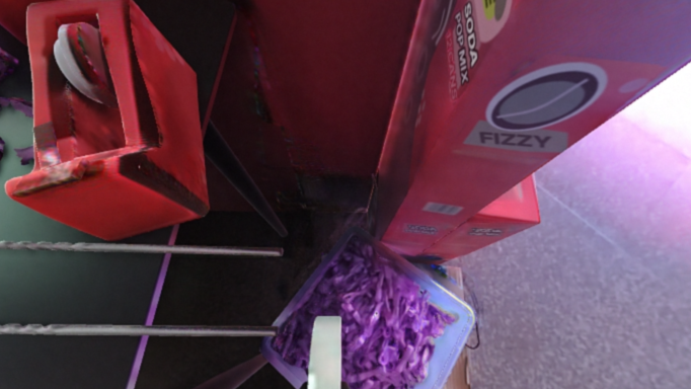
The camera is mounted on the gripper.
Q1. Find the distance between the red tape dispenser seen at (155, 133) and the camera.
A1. around 5.5 in

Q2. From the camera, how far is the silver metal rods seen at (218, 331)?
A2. around 5.3 in

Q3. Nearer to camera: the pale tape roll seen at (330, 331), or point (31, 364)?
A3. the pale tape roll seen at (330, 331)

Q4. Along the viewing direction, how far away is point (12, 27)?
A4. around 8.4 in

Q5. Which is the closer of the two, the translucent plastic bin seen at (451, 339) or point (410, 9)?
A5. point (410, 9)

